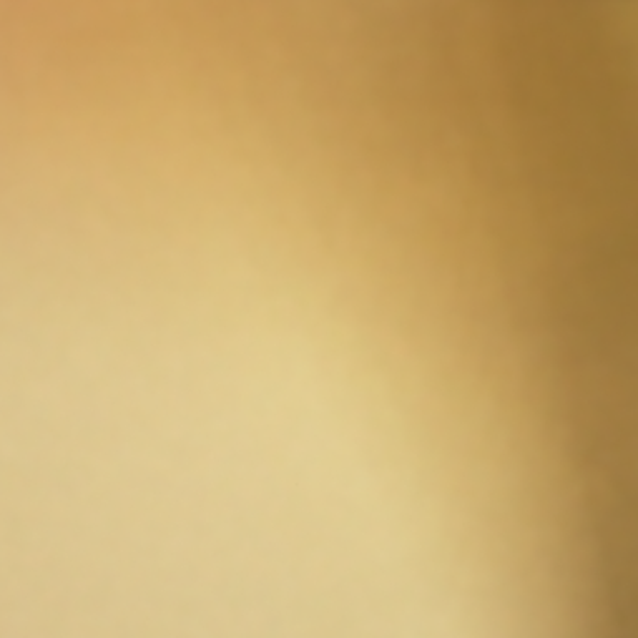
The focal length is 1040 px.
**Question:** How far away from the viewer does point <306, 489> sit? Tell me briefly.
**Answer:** Looks like 7.4cm.

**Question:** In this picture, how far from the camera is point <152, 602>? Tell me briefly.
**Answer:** About 7.6cm from the camera.

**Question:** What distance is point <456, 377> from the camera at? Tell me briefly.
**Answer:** Around 7.2cm.

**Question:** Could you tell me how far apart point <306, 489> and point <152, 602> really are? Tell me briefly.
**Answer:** Best guess: 1.4cm.

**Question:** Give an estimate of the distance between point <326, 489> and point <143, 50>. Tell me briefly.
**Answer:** About 3.3cm.

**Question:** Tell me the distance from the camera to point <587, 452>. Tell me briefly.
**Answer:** Somewhere near 7.3cm.

